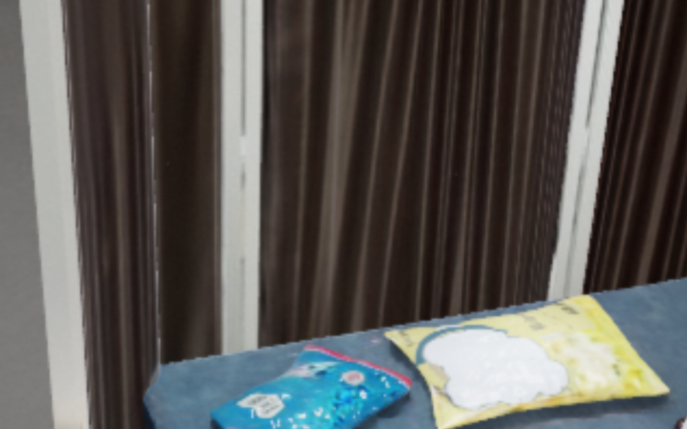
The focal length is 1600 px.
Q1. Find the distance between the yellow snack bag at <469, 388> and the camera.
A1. 1.58 metres

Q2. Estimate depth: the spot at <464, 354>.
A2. 1.63 metres

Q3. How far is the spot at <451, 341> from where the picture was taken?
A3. 1.65 metres

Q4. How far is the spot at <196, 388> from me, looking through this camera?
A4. 1.62 metres

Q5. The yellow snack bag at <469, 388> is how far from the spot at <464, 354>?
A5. 0.05 metres

